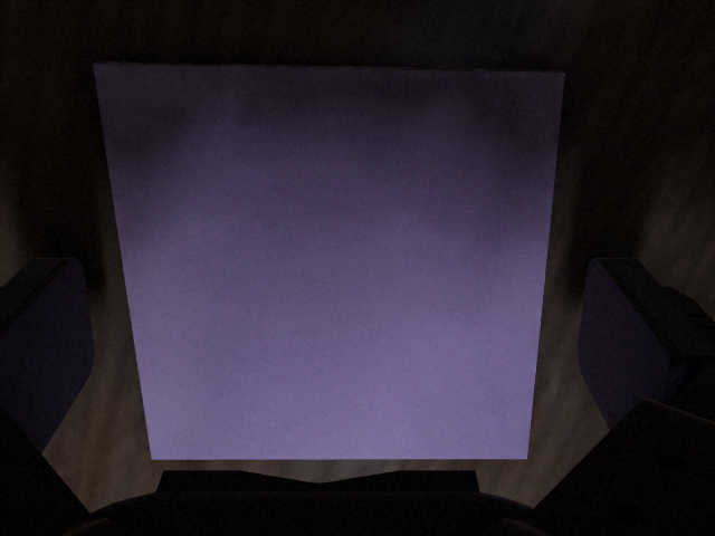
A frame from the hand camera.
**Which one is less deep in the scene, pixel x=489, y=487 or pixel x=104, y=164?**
pixel x=104, y=164

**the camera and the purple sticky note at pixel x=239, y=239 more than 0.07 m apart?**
Yes.

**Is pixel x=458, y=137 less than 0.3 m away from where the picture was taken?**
Yes.

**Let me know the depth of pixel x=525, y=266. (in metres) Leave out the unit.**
0.146

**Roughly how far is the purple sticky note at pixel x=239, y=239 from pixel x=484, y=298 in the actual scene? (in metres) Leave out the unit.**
0.046

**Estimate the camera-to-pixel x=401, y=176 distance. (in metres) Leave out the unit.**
0.139

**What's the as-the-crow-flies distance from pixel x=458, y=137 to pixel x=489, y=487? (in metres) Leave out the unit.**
0.076

